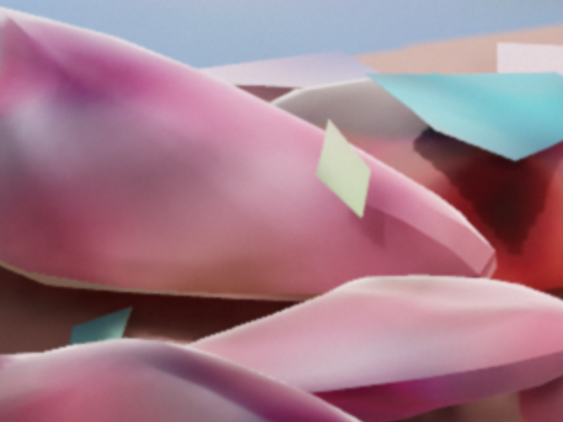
Can you tell how far the surface at (x=551, y=376) is from the camera in centimeters? Roughly is fine.
=> 49
What is the Euclidean distance between the surface at (x=399, y=232) and the surface at (x=93, y=276) in centimeters? Roughly is fine.
=> 6
how far is it the surface at (x=43, y=91) to the surface at (x=312, y=323)
(Unit: centimeters) Roughly is fine.
=> 9
Quick one: depth of the surface at (x=328, y=267) in centimeters? Roughly is fine.
=> 56
